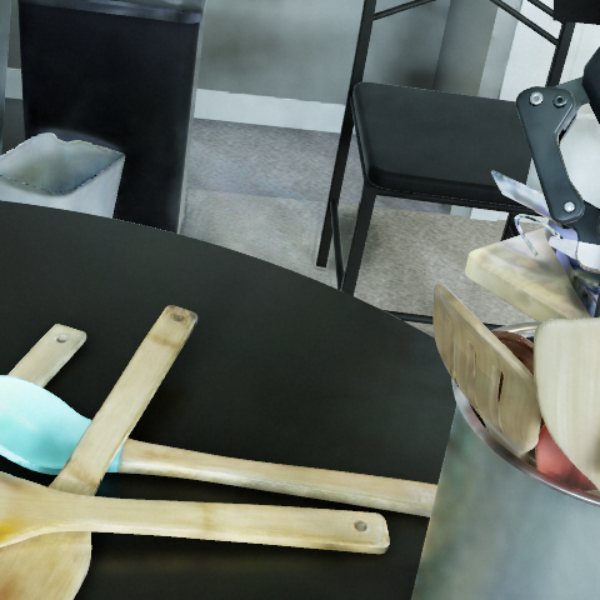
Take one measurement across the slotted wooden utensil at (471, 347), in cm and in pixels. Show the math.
Real size ≈ 6.7 cm
Edges: (433, 293), (537, 441)
Size in pixels = sqrt((537 - 433)^2 + (441 - 293)^2) = 181 px
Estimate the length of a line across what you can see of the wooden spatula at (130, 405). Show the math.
Real size ≈ 2.5 cm
Edges: (110, 392), (142, 413)
Size in pixels = sqrt((142 - 110)^2 + (413 - 392)^2) = 38 px
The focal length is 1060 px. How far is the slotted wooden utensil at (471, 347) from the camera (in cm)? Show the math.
Depth = focal length * real size / size in pixels = 1060 * 6.7 / 181 = 39.2 cm
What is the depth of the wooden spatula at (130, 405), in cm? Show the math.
Depth = focal length * real size / size in pixels = 1060 * 2.5 / 38 = 69.7 cm
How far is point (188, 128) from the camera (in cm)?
220.6
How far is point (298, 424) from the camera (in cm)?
70.4
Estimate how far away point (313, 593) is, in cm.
57.7
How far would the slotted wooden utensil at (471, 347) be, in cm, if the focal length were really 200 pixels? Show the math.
Depth = focal length * real size / size in pixels = 200 * 6.7 / 181 = 7.4 cm
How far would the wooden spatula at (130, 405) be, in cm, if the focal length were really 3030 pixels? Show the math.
Depth = focal length * real size / size in pixels = 3030 * 2.5 / 38 = 199.3 cm
